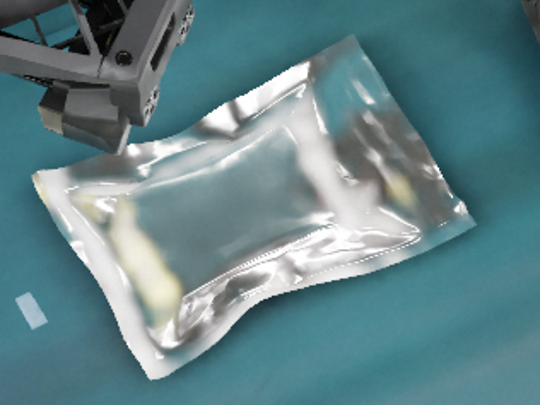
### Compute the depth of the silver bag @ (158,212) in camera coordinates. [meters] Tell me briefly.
The camera is 0.851 m from the silver bag @ (158,212).

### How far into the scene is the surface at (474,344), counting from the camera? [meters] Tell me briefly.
The surface at (474,344) sits about 0.849 m away.

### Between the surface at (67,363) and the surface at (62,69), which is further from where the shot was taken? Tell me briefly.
The surface at (67,363), by depth.

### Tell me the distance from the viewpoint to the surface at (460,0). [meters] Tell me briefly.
The depth is 0.945 m.

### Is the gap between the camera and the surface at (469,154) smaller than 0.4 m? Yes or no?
no

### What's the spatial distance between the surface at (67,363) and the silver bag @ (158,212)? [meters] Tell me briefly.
About 0.080 m, straight-line.

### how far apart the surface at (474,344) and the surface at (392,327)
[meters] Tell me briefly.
That's roughly 0.039 m.

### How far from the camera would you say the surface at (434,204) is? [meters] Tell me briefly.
0.874 m, roughly.

